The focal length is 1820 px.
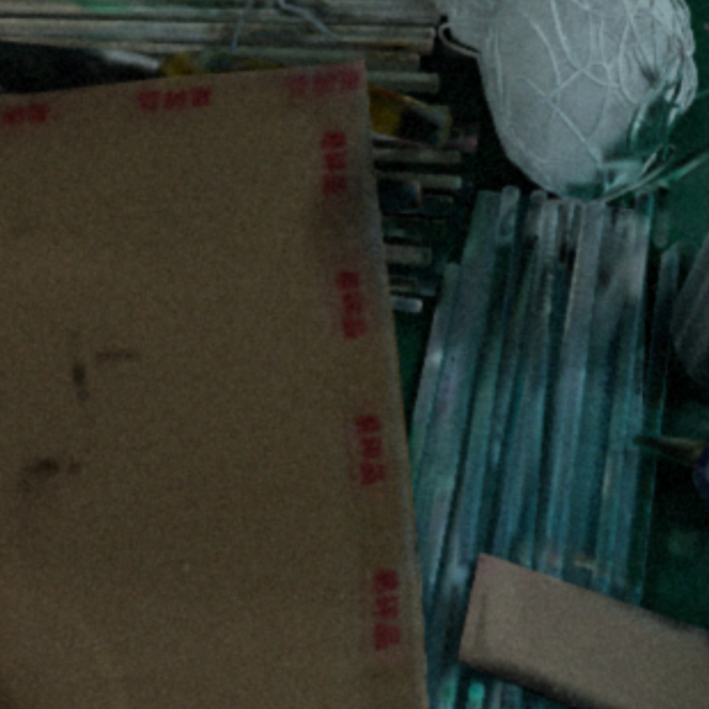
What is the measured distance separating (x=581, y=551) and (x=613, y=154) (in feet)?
0.488

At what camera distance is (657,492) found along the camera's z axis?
0.663m

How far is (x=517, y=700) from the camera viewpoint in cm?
61.0

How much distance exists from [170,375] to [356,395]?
0.067 meters

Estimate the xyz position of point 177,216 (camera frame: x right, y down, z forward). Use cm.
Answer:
(-6.5, -5.1, 66.8)

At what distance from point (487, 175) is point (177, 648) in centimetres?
23.3

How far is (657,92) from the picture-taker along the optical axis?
68.3 centimetres

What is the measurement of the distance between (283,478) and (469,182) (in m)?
0.161

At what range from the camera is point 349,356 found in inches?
25.18

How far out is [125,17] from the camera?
740 millimetres

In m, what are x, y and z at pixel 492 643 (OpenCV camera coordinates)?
(0.046, 0.096, 0.614)

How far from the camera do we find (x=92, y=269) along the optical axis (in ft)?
2.167

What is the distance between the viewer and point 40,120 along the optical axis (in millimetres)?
687

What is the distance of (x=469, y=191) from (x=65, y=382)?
0.181 metres

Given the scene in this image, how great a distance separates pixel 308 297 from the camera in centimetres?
65.1

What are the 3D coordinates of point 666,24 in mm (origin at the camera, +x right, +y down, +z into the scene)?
(119, -126, 692)

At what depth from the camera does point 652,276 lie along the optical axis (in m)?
0.706
